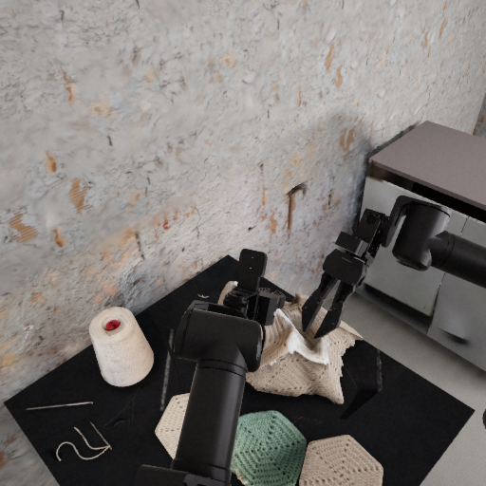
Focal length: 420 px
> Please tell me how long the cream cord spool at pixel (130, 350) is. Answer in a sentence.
The object referred to as the cream cord spool at pixel (130, 350) is roughly 187 mm long.
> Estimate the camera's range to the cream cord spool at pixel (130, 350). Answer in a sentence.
The cream cord spool at pixel (130, 350) is at a depth of 930 mm.
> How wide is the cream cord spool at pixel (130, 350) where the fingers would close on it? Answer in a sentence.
A grasp on the cream cord spool at pixel (130, 350) requires a jaw opening of about 115 mm.
